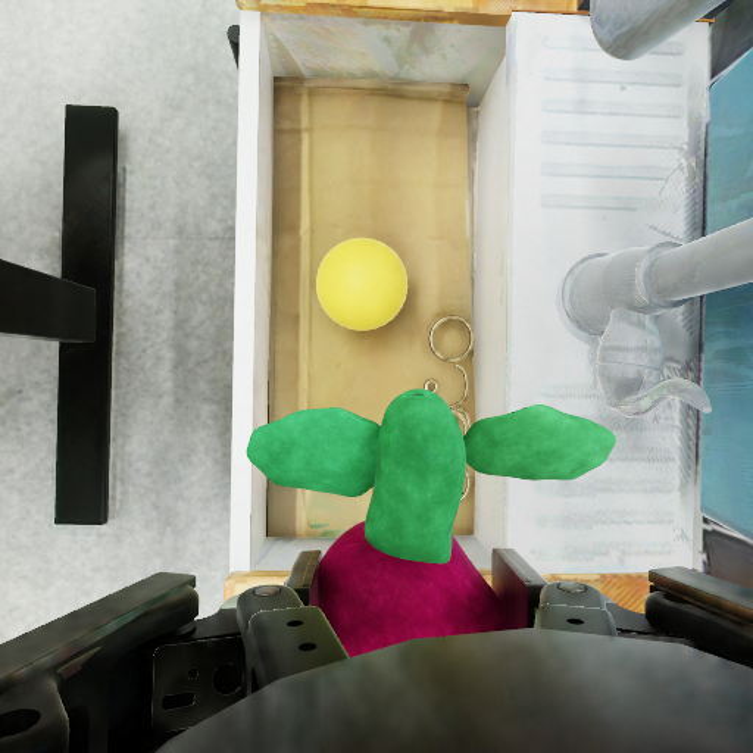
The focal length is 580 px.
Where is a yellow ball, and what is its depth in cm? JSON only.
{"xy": [355, 296], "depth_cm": 36.5}
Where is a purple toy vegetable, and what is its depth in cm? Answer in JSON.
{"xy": [378, 599], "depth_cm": 13.2}
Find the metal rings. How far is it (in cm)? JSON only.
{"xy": [466, 425], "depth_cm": 42.6}
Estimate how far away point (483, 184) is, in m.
0.429
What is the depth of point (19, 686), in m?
0.076
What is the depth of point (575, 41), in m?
0.339
